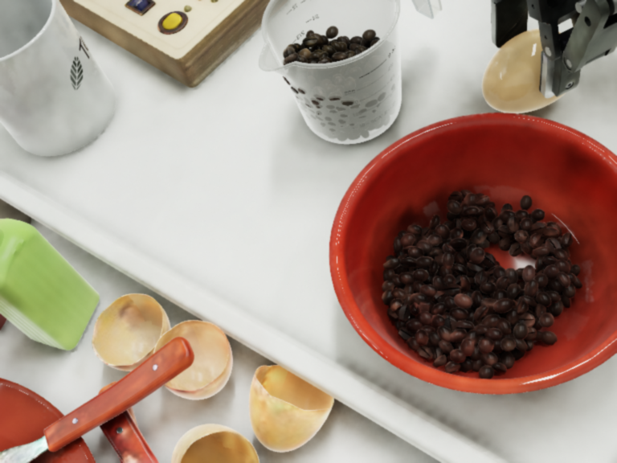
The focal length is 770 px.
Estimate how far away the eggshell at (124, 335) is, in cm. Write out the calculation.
Real span ≈ 4.6 cm
Opposite edges: (100, 360), (158, 302)
Span in the image = sqrt((158 - 100)^2 + (360 - 302)^2) = 82 px
Distance from the camera = focal length * real span / span in the image = 770 * 4.6 / 82 = 43.2 cm
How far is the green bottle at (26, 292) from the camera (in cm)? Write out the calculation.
Real span ≈ 4.9 cm
Opposite edges: (3, 315), (63, 258)
Span in the image = sqrt((63 - 3)^2 + (315 - 258)^2) = 83 px
Distance from the camera = focal length * real span / span in the image = 770 * 4.9 / 83 = 45.5 cm
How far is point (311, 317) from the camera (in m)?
0.452
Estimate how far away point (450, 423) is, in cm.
40.1
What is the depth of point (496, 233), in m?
0.441
